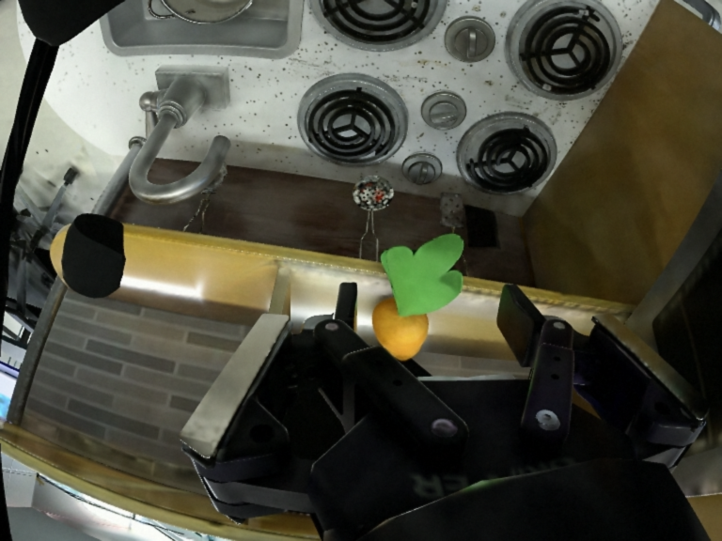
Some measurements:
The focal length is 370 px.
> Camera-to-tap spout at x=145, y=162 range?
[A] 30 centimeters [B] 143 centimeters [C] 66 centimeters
A
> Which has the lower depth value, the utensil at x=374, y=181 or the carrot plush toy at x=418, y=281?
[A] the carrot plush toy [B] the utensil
A
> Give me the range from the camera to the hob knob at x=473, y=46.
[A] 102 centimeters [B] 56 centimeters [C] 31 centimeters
C
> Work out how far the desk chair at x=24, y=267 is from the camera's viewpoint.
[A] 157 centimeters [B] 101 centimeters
B
